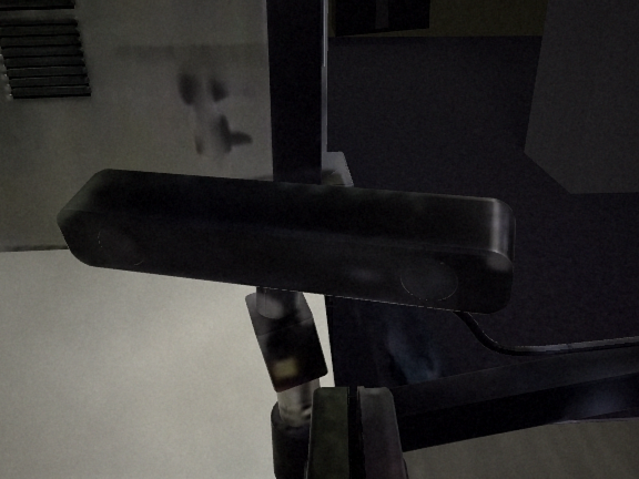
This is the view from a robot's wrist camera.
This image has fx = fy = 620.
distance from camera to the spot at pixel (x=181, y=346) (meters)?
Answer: Around 0.636 meters.
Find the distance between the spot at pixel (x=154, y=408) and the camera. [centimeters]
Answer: Around 55.8 centimeters.
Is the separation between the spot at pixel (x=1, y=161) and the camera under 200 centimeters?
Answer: Yes.
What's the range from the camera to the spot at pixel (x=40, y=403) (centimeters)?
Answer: Around 56.5 centimeters.
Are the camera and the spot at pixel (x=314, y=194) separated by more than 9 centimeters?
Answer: Yes.
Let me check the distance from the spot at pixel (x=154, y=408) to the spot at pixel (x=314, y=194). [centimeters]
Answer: Around 39.5 centimeters.
